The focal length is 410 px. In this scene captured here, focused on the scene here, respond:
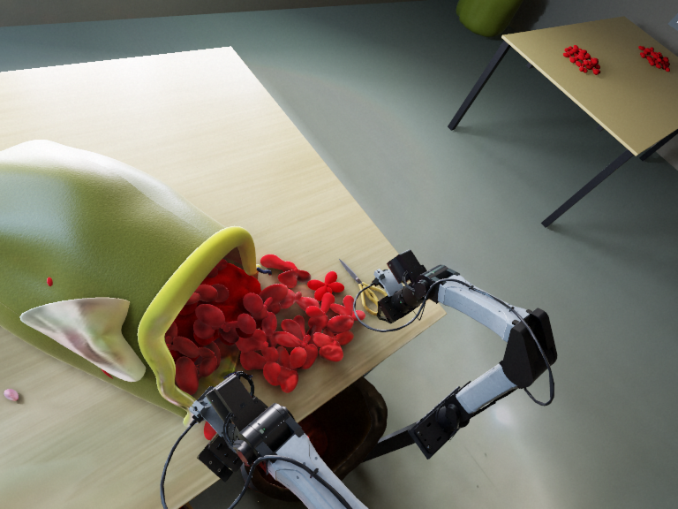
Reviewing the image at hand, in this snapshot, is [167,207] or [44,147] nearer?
[167,207]

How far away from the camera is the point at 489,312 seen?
2.656 ft

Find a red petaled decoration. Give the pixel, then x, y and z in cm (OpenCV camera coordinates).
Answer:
(214, 316), at (-27.6, 13.8, 90.8)

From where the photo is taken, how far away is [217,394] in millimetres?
635

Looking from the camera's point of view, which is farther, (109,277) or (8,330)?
(8,330)

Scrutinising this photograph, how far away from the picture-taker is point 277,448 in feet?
1.905

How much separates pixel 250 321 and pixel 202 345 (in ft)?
0.513

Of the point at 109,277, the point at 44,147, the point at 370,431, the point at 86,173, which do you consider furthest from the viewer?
the point at 370,431

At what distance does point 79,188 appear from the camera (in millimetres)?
837

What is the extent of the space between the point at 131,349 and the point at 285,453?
0.420 m

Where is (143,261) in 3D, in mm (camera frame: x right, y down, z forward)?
(-382, 13, 799)

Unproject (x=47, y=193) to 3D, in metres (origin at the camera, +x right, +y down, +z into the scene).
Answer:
(-0.592, -0.123, 0.829)

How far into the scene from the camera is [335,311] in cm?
115.3

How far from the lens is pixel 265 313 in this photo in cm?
100.6

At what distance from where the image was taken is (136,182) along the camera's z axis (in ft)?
2.962

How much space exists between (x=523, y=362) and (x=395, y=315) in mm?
347

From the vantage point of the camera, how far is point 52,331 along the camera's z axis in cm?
74.0

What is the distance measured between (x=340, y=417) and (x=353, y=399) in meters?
0.163
